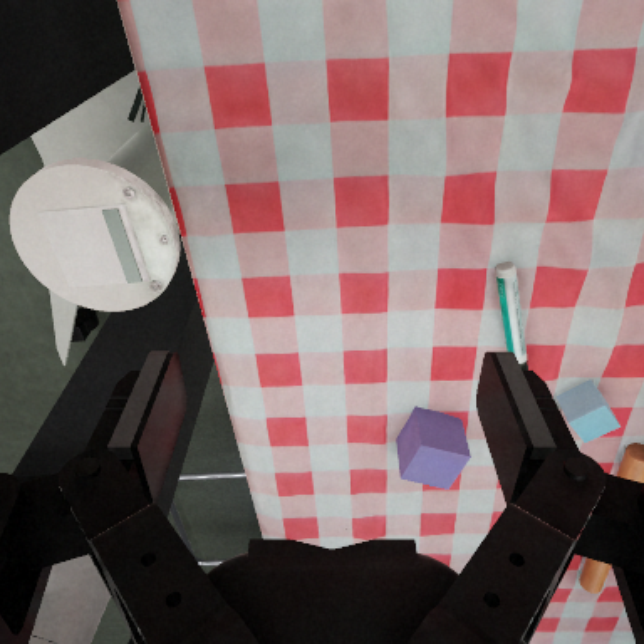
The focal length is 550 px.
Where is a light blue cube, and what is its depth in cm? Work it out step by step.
Location: (594, 423)
Endpoints: (575, 385), (600, 435)
Apparent size = sqrt((600 - 575)^2 + (435 - 385)^2) = 56 px
Physical size ≈ 5.0 cm
Depth = focal length * physical size / apparent size = 550 * 5.0 / 56 = 49.1 cm
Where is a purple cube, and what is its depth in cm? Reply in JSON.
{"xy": [425, 441], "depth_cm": 50.3}
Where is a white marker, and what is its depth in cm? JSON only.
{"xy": [514, 346], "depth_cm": 47.5}
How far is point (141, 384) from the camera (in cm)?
13.7
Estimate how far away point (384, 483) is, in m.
0.603
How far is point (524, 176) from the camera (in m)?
0.403
